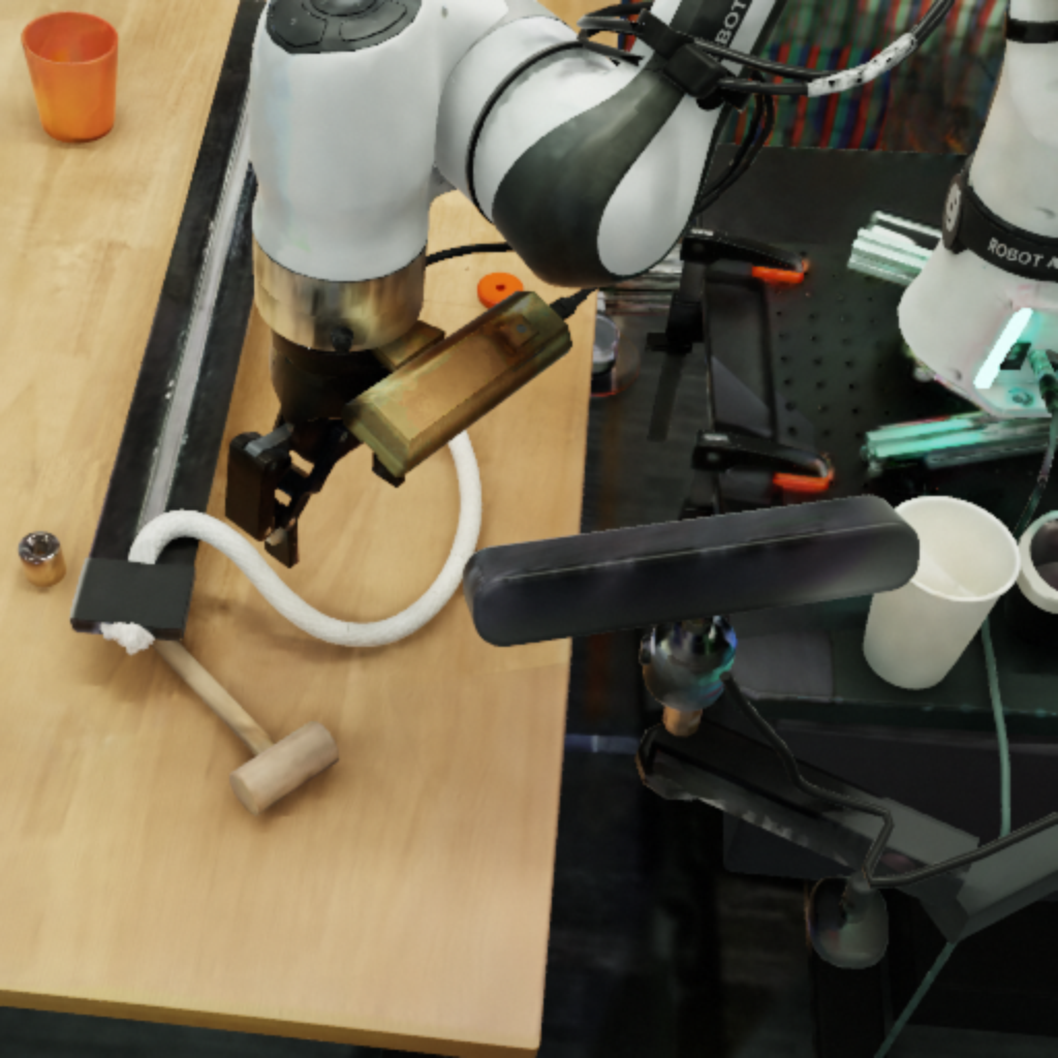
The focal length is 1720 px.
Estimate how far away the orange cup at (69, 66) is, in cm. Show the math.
True span ≈ 10.6 cm
Opposite edges: (69, 10), (69, 142)
Apparent span = 142 - 10 = 132 px
Distance from the camera = focal length * true span / apparent span = 1720 * 10.6 / 132 = 138.1 cm
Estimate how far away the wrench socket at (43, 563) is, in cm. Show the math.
True span ≈ 3.8 cm
Opposite edges: (34, 531), (50, 586)
Apparent span = sqrt((50 - 34)^2 + (586 - 531)^2) = 57 px
Distance from the camera = focal length * true span / apparent span = 1720 * 3.8 / 57 = 114.7 cm
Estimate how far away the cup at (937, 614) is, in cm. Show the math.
True span ≈ 13.0 cm
Opposite edges: (919, 687), (967, 502)
Apparent span = sqrt((967 - 919)^2 + (687 - 502)^2) = 191 px
Distance from the camera = focal length * true span / apparent span = 1720 * 13.0 / 191 = 117.1 cm
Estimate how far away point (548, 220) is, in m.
0.79
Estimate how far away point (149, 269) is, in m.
1.35
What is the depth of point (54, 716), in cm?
108.6
